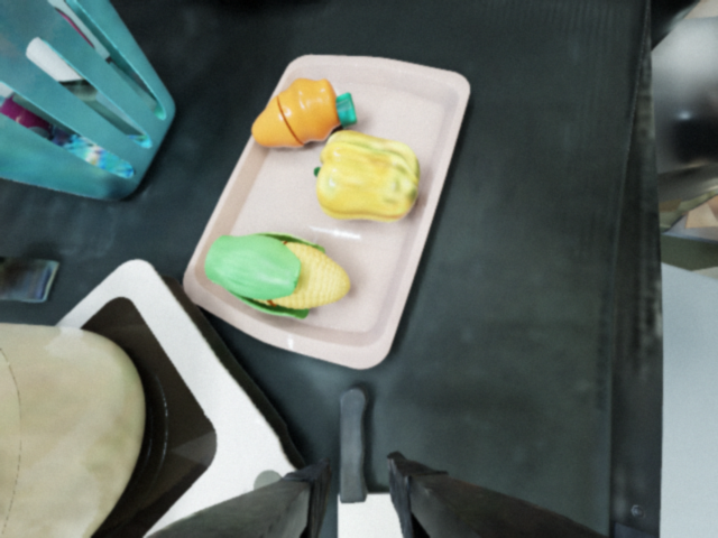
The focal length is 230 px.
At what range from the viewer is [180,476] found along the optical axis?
0.112 m

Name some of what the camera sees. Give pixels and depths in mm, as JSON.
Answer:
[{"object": "yellow pepper", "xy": [383, 178], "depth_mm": 121}, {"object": "blue basket", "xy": [94, 151], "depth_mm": 216}, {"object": "orange carrot", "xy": [302, 104], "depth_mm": 149}]

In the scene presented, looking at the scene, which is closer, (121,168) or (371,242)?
(371,242)

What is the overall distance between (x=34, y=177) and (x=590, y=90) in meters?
0.377

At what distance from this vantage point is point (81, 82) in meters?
0.183

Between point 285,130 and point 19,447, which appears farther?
point 285,130

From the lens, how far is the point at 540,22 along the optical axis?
0.185m

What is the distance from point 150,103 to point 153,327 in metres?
0.215

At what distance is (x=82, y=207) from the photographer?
20.5cm

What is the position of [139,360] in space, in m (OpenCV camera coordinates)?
(-0.121, 0.051, 0.128)

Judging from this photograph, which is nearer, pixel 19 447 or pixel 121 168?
pixel 19 447

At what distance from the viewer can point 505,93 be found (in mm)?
175

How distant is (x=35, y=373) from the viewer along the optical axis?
0.281ft

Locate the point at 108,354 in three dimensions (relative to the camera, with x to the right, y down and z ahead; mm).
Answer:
(-123, 42, 113)

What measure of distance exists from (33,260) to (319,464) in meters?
0.270

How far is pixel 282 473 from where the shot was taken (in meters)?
0.108

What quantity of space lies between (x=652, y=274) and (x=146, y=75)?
370 millimetres

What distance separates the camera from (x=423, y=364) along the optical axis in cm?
14.0
